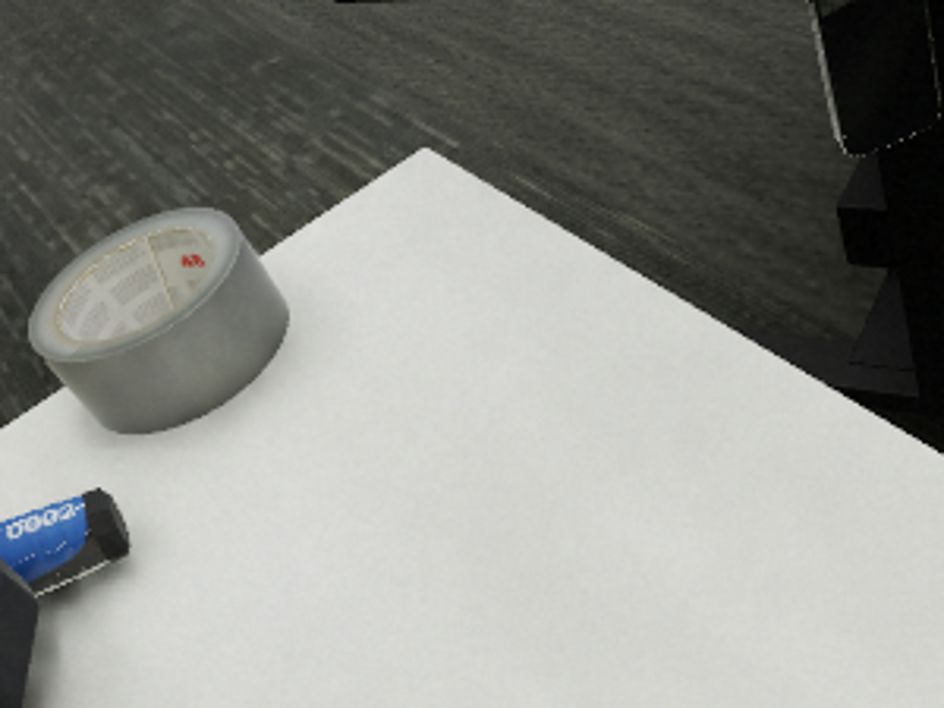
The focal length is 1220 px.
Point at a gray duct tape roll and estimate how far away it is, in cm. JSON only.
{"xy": [168, 338], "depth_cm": 51.5}
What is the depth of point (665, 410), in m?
0.461
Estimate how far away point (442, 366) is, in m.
0.519
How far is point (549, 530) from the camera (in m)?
0.435
